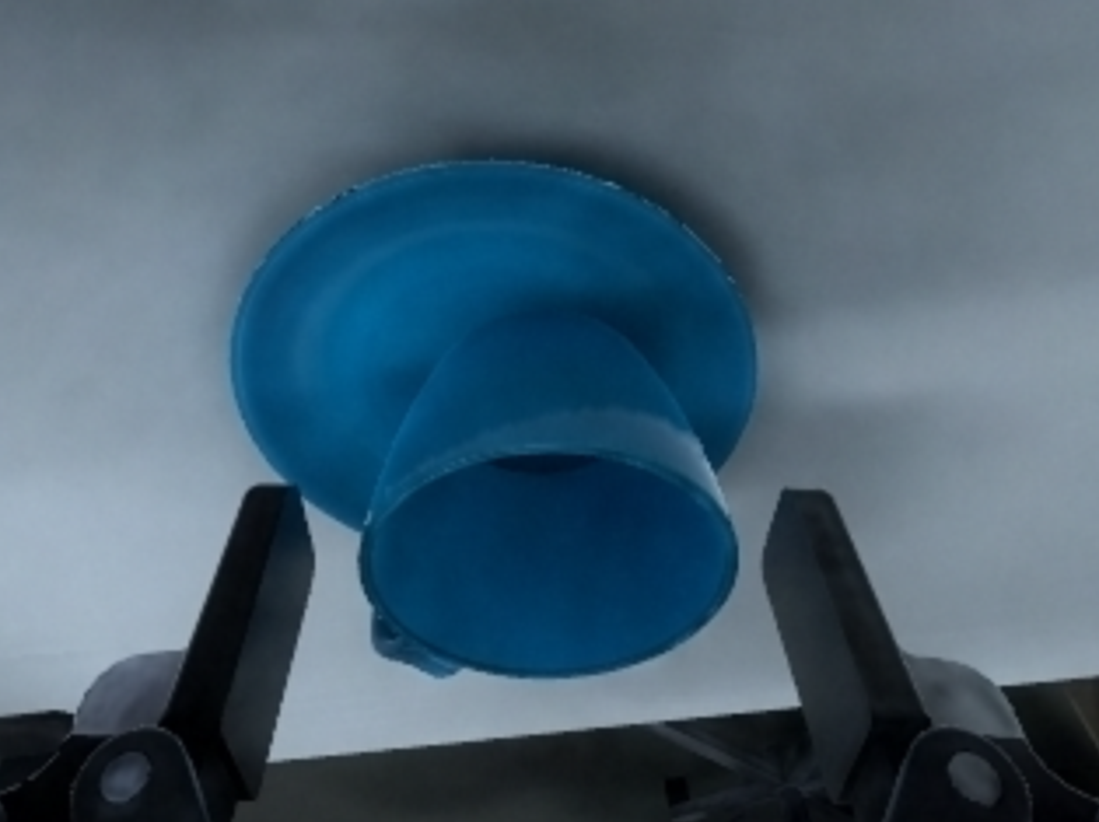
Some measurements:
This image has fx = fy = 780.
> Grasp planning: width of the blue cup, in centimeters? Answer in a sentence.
The blue cup is approximately 5.0 cm in width.
